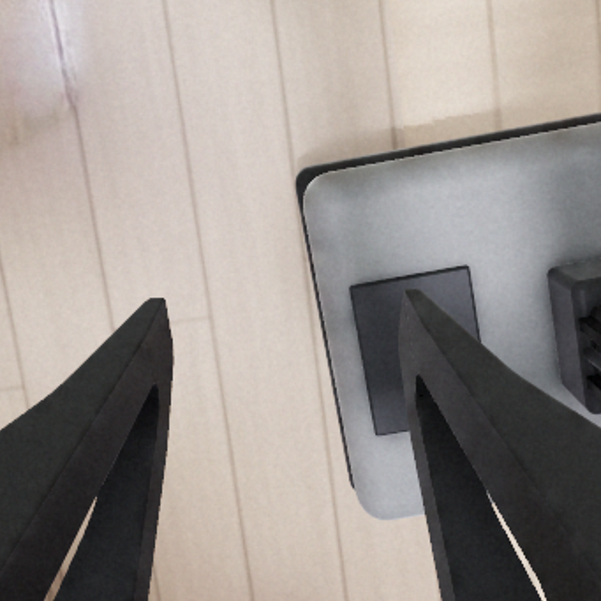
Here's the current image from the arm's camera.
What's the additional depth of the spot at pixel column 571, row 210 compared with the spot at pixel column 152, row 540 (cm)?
67.6
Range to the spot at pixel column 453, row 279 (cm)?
79.8
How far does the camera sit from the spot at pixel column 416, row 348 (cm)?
10.5
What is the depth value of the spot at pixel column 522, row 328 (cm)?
82.4
